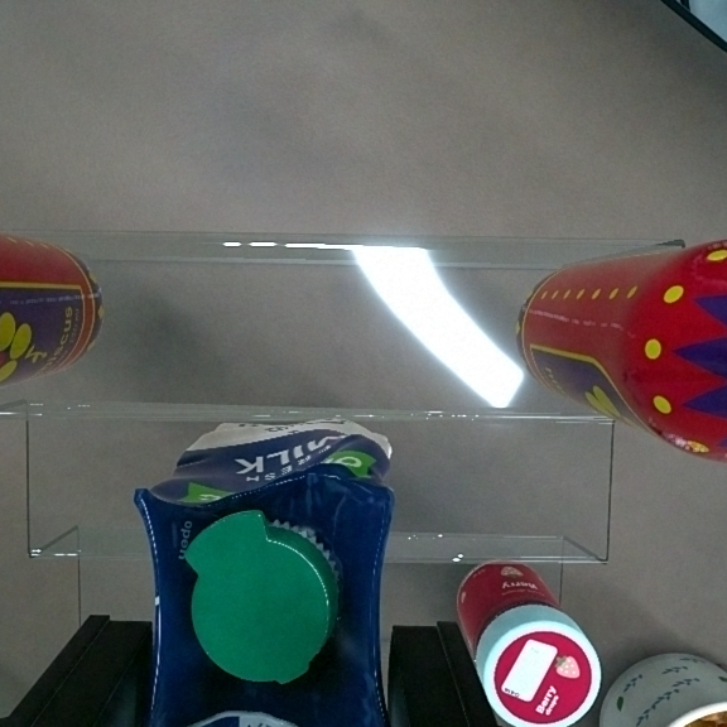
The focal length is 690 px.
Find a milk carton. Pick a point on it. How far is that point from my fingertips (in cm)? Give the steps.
Where the fingertips would meet: pixel (275, 646), depth: about 16.7 cm
Milk carton: pixel (225, 573), depth: about 14.7 cm
Ahead = object depth - fingertip depth = 14.7 - 16.7 = -2.0 cm
Right of the fingertips: about -0.9 cm
Down from the fingertips: about -2.4 cm
Total distance = sqrt(ahead^2 + right^2 + down^2) = sqrt((-2.0)^2 + (-0.9)^2 + (-2.4)^2) = 3.3 cm
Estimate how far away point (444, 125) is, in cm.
40.7
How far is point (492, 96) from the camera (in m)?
0.405
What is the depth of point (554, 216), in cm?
41.1
